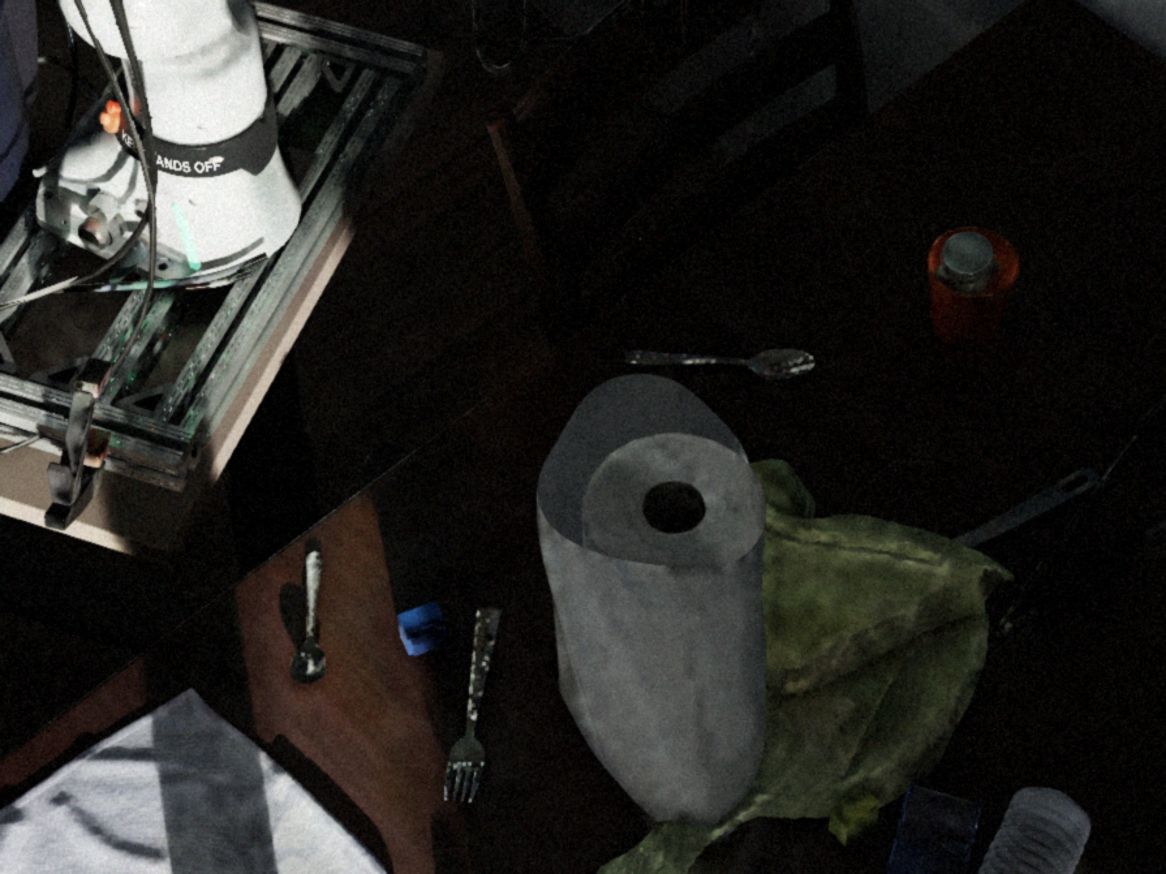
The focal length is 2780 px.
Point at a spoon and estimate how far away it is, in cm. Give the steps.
Position in the image: (777, 366)
Edge pixels: (625, 364), (814, 364)
Apparent size = 814 - 625 = 189 px
Real size ≈ 15.9 cm
Distance = focal length × real size / apparent size = 2780 × 15.9 / 189 = 233.9 cm
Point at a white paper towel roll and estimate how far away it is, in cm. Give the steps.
Position in the image: (663, 636)
Edge pixels: (651, 375), (651, 816)
Apparent size = 816 - 375 = 441 px
Real size ≈ 32.9 cm
Distance = focal length × real size / apparent size = 2780 × 32.9 / 441 = 207.4 cm
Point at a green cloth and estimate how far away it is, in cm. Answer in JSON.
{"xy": [827, 683], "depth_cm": 212.8}
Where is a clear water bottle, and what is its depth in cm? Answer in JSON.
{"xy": [1031, 856], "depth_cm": 201.5}
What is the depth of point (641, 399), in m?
2.04
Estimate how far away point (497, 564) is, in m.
2.23
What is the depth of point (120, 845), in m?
2.08
